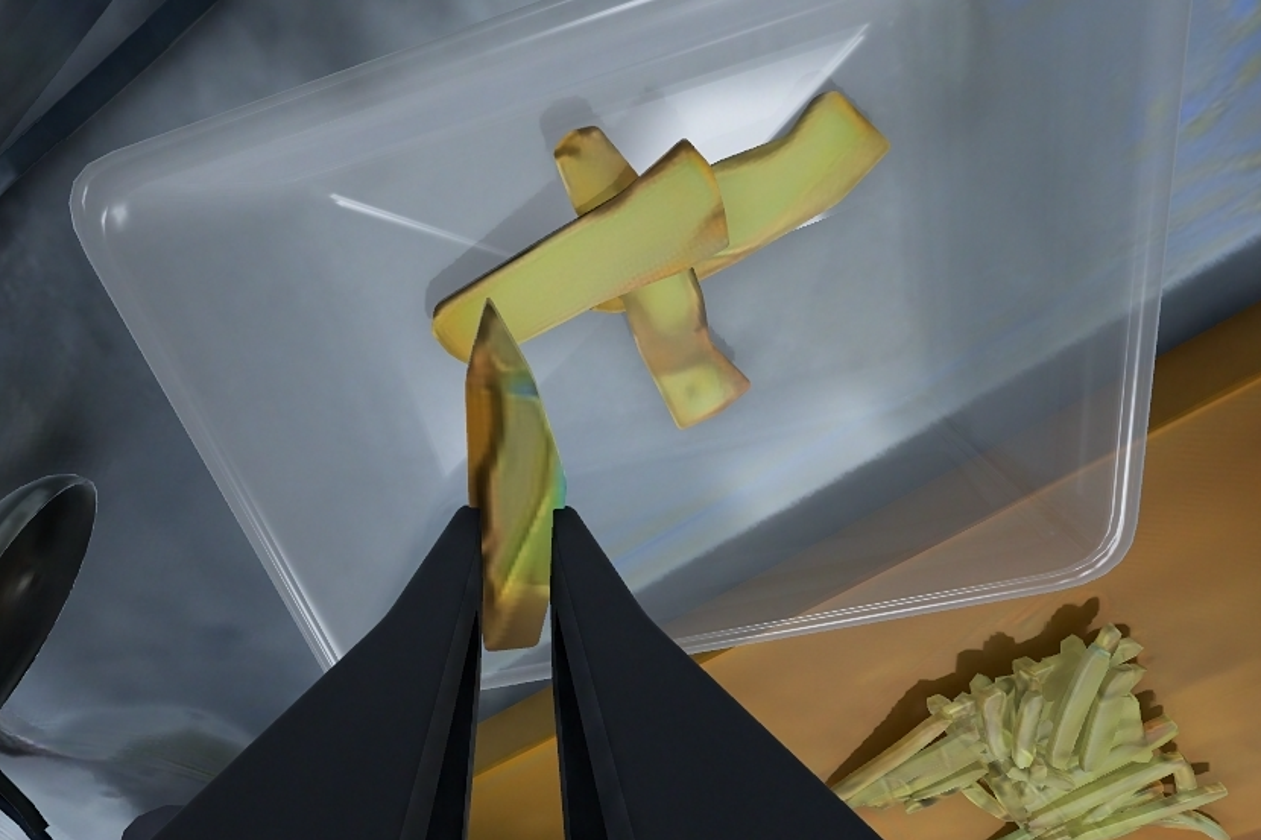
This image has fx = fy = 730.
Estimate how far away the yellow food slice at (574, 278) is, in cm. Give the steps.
Physical size ≈ 7.6 cm
Edge pixels: (457, 358), (716, 184)
Size in the image = √((716 - 457)² + (358 - 184)²) = 312 px
Distance = focal length · physical size / size in the image = 730 · 7.6 / 312 = 17.8 cm
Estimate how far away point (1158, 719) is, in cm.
20.6
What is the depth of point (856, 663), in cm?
21.2
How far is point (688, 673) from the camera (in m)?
0.066
